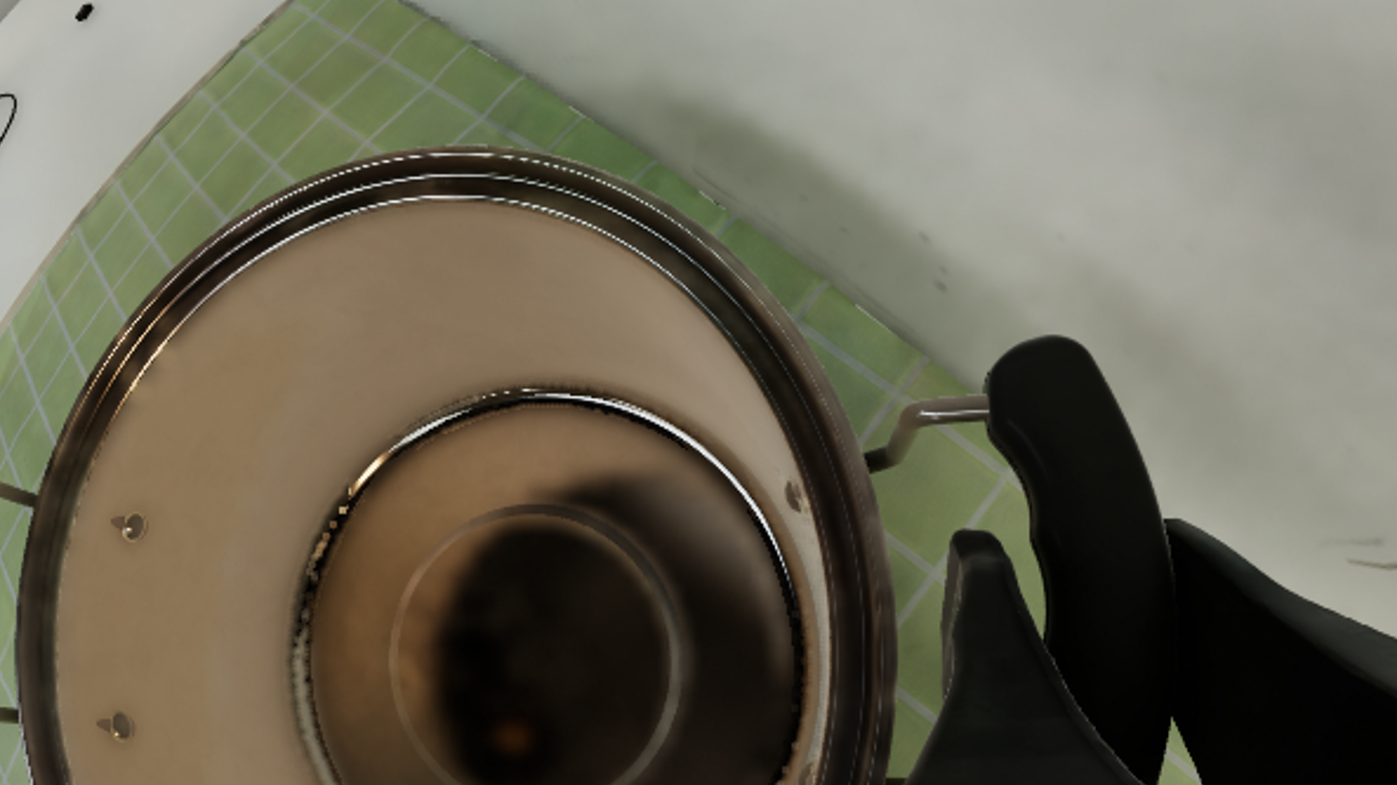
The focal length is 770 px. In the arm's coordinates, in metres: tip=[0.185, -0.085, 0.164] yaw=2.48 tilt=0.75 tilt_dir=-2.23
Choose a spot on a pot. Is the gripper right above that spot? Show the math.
Pot: pixel (670, 541)
Going straight down, the gripper lands at: (937, 633)
Gap right in the picture ≈ -0.089 m
Gap up in the picture ≈ 0.033 m
Picture right, in the arm's axes = (cos(yaw), sin(yaw)) = (cos(2.48), sin(2.48)) = (-0.789, 0.614)
Picture up, in the arm's axes = (-sin(yaw), cos(yaw)) = (-0.614, -0.789)
Move = gap right * picture right + gap up * picture up = -0.089 * (-0.789, 0.614) + 0.033 * (-0.614, -0.789) = (0.050, -0.081) m
Target = tip + move = (0.185, -0.085) + (0.050, -0.081) = (0.235, -0.166) m
Length of the move = sqrt(0.050^2 + (-0.081)^2) = 0.095 m
Lined up (within 0.02 m)? 0.095 >= 0.02, so no
